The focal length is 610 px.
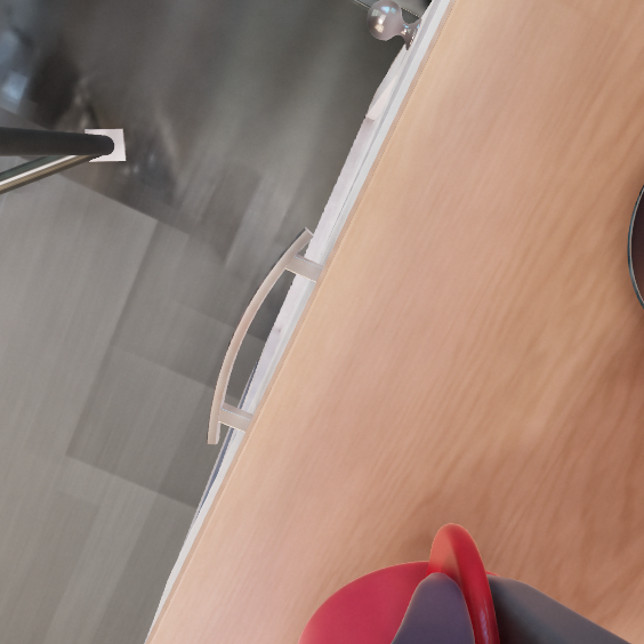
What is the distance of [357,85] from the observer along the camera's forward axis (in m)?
1.029

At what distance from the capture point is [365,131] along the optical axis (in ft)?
2.951

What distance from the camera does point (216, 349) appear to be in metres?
1.156

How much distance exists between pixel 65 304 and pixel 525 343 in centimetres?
108.9

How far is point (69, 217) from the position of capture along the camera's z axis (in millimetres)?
1098

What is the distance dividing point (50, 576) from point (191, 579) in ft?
4.164

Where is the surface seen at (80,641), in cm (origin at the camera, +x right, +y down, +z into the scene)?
(-52.3, 69.2, 133.3)

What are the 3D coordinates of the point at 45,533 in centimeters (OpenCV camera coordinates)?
(-57.0, 43.6, 126.6)

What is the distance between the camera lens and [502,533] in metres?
0.215

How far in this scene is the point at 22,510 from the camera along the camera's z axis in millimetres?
1253

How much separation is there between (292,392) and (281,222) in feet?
2.999

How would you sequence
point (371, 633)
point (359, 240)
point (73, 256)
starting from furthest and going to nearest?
point (73, 256) > point (359, 240) > point (371, 633)

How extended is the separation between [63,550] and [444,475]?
1285mm

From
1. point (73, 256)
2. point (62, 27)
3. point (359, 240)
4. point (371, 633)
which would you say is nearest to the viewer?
point (371, 633)

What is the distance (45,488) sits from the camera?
48.77 inches

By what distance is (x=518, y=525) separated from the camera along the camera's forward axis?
214 mm

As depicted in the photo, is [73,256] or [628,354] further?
[73,256]

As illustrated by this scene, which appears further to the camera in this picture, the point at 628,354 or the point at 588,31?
the point at 628,354

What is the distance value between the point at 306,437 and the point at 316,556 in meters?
0.047

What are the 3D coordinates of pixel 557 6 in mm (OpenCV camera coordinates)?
(67, -90, 171)

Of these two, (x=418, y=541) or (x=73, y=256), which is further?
(x=73, y=256)

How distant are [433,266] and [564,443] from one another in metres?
0.077

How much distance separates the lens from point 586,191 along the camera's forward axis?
0.184 metres
